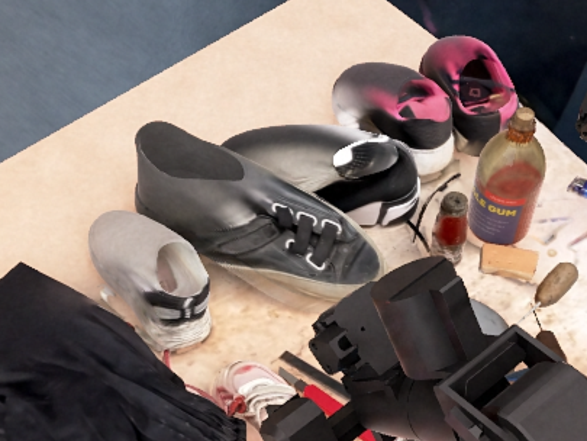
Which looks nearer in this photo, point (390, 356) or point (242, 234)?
point (390, 356)

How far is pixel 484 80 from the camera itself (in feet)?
5.65

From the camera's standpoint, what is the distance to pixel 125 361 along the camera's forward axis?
52.83 inches

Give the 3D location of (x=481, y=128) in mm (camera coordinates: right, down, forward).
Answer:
(217, -106, 1645)

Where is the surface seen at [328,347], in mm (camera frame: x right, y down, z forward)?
(23, 85, 960)

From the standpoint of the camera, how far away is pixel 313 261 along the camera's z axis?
4.892ft

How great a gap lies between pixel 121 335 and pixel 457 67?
52.7 cm

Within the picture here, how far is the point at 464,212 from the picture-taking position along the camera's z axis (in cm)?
151.3

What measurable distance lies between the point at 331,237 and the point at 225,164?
0.15 m

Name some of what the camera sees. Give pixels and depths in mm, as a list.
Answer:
- black metal strip [312, 370]: 1460 mm
- tan block [505, 257]: 1563 mm

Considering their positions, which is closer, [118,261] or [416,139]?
[118,261]

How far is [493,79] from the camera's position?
1721 mm

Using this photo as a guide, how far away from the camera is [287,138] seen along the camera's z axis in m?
1.56

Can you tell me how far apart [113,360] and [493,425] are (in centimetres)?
55.5

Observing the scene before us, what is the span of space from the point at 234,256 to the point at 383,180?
0.588 feet

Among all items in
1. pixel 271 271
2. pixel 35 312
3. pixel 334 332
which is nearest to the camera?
pixel 334 332

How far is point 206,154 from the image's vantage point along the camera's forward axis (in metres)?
1.57

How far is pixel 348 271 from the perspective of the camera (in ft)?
4.91
